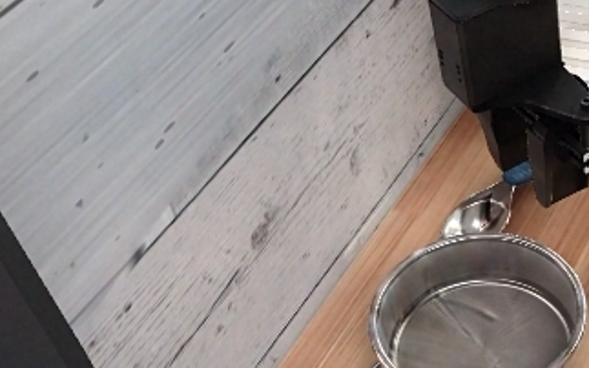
### What distance separates the silver metal pot at x=464, y=367 from the camera?
That's 44.8 cm.

### From the camera, how far is pixel x=487, y=357?
44.8 cm, roughly.

### How long would a straight line from pixel x=473, y=88 to the silver metal pot at x=464, y=367 be?
Close to 13.3 cm.

